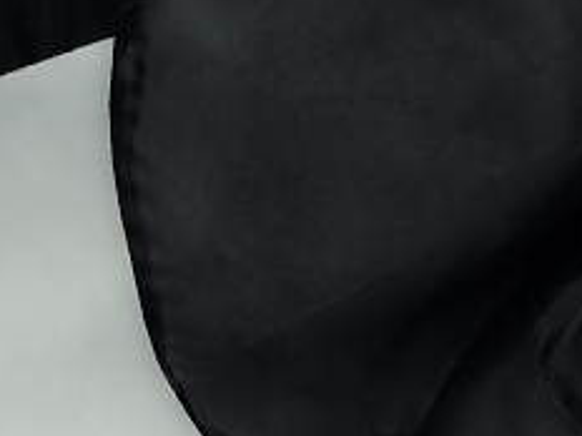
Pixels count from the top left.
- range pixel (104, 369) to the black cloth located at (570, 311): 13.4 cm
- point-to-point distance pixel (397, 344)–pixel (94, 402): 9.0 cm
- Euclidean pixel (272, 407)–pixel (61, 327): 6.6 cm
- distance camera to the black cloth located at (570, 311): 37.8 cm
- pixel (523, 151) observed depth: 38.9 cm
